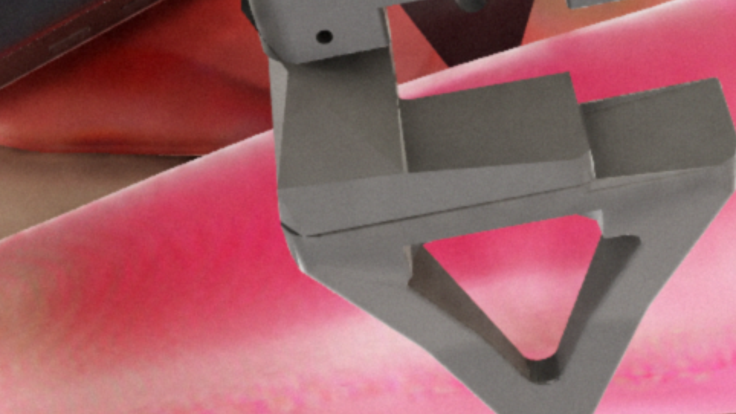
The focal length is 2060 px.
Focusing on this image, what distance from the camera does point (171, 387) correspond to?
0.387m

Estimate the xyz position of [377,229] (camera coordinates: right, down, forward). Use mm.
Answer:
(1, 3, 299)

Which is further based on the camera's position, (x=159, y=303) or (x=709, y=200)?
(x=159, y=303)

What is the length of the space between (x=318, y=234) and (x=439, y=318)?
36 millimetres

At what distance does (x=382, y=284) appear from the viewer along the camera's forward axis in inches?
12.29

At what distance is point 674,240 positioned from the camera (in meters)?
0.313

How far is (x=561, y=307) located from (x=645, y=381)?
0.024 meters

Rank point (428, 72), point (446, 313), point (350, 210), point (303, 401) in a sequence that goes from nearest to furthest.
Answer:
point (350, 210) < point (446, 313) < point (303, 401) < point (428, 72)

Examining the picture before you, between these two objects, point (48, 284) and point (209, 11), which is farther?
point (209, 11)

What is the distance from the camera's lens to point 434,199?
296 millimetres

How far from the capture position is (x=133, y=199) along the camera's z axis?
0.401m

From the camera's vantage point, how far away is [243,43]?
503 mm

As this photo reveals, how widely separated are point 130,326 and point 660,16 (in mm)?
116

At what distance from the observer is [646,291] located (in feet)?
1.077

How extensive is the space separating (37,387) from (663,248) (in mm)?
136

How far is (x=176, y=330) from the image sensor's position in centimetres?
38.4

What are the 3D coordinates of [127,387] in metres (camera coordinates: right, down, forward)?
(-0.045, 0.034, 0.388)

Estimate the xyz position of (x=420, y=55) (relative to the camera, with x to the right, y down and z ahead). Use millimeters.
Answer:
(13, -36, 496)

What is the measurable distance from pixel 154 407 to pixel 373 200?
0.109 metres

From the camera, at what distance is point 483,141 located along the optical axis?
0.983ft

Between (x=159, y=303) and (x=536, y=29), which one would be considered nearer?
(x=159, y=303)

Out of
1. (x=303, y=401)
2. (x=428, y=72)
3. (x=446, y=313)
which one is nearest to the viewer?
(x=446, y=313)

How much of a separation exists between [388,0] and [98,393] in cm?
12.4
